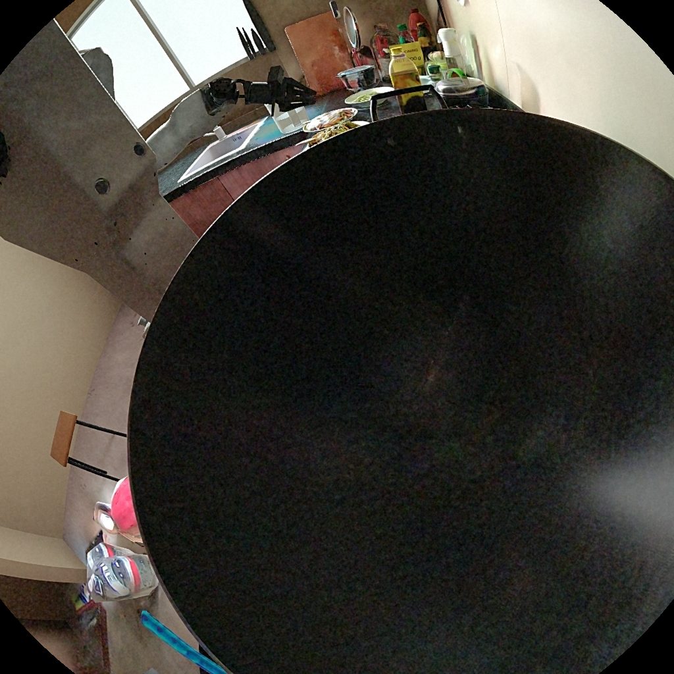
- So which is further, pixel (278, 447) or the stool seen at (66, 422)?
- the stool seen at (66, 422)
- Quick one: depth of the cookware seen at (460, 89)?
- 508 millimeters
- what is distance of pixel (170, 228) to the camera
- 527 millimeters
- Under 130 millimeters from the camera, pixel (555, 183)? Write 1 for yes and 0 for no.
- 0
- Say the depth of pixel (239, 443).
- 187 millimeters
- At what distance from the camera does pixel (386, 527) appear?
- 160 millimeters
